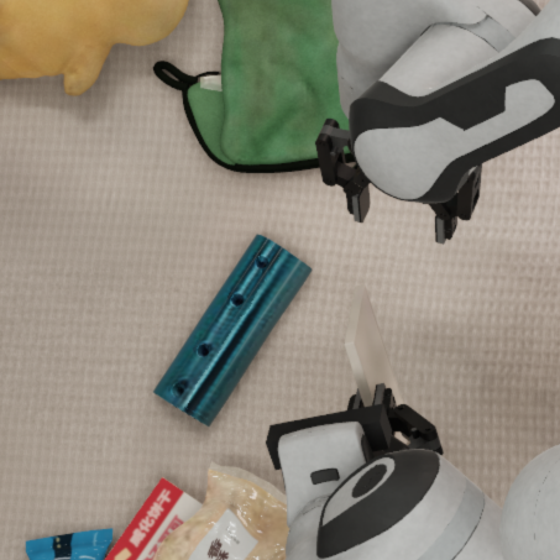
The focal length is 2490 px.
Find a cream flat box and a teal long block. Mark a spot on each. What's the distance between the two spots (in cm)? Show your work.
Cream flat box: at (376, 360), depth ≈ 206.2 cm
Teal long block: at (236, 301), depth ≈ 222.4 cm
Offset in the image plane ≈ 13.4 cm
Depth offset = 222.4 - 206.2 = 16.2 cm
Distance = sqrt(offset in the image plane^2 + depth offset^2) = sqrt(13.4^2 + 16.2^2) = 21.0 cm
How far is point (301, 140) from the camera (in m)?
2.251
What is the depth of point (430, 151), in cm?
176.7
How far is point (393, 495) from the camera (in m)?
1.731
